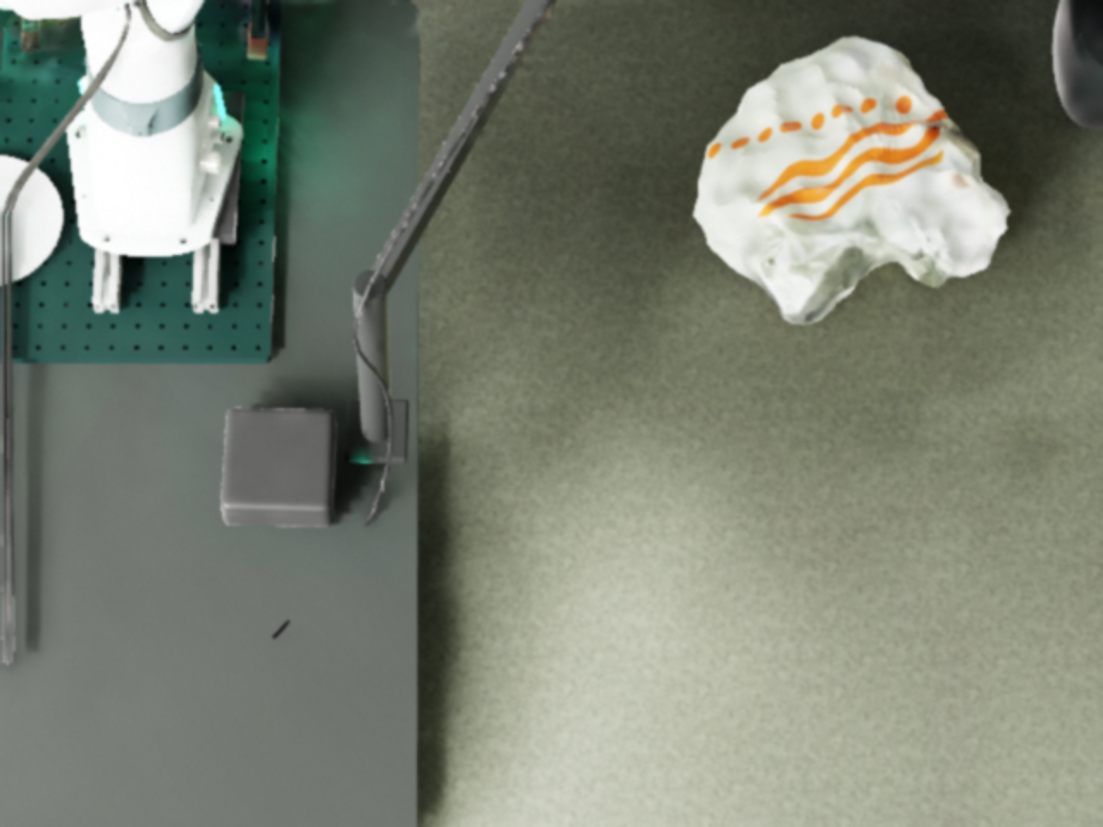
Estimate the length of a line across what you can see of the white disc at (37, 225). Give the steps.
Real span ~ 5.4 cm
Edge pixels: (12, 225), (61, 225)
Span in the image = 61 - 12 = 49 px
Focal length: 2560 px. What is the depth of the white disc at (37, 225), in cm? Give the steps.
Distance = focal length * real span / span in the image = 2560 * 5.4 / 49 = 282.1 cm
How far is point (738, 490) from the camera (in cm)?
368.4
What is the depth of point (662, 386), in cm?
375.3
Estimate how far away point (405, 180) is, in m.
2.803
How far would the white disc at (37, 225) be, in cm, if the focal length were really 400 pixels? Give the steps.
Distance = focal length * real span / span in the image = 400 * 5.4 / 49 = 44.1 cm
